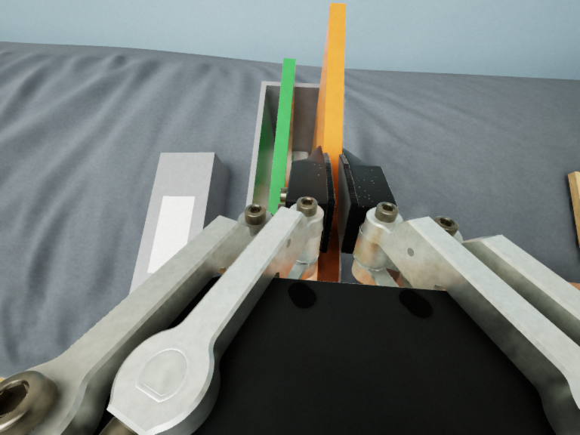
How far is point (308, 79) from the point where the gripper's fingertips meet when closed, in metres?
0.38

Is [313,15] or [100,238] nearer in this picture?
[100,238]

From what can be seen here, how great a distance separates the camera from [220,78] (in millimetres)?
451

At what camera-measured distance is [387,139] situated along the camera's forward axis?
0.38 meters

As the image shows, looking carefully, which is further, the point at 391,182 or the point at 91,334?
the point at 391,182

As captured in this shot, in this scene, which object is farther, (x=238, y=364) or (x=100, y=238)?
(x=100, y=238)

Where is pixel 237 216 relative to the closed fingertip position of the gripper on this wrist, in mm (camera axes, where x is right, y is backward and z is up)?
(-91, -222, -33)

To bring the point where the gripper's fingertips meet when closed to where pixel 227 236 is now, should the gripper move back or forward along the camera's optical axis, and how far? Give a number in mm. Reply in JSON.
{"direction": "back", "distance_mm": 78}

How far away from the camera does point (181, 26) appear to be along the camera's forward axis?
45.6cm

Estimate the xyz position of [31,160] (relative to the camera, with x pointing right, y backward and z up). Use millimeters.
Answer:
(-415, -406, 92)

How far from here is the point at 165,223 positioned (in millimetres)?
293

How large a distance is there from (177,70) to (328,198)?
0.52 meters

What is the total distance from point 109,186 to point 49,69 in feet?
0.98

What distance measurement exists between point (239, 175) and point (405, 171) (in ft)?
0.78

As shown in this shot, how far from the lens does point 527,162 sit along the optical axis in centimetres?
36.4

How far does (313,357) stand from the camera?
0.121 feet

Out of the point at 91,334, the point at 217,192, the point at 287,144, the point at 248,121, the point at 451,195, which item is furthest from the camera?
the point at 248,121

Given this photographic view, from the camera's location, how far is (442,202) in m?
0.35

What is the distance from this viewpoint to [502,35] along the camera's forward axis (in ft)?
1.32

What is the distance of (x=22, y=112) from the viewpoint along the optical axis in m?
0.43

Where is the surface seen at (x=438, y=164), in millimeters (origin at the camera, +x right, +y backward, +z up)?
(213, -364, 77)

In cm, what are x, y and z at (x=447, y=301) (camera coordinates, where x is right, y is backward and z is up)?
(2.8, -4.5, -1.5)

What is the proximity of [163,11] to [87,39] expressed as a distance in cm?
20.2

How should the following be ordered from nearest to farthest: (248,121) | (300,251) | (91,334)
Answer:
1. (91,334)
2. (300,251)
3. (248,121)

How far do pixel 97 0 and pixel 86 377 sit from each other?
643 millimetres

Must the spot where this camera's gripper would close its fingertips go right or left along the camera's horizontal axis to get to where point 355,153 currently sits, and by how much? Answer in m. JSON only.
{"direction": "right", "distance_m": 0.076}

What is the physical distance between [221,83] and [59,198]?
1.033 ft
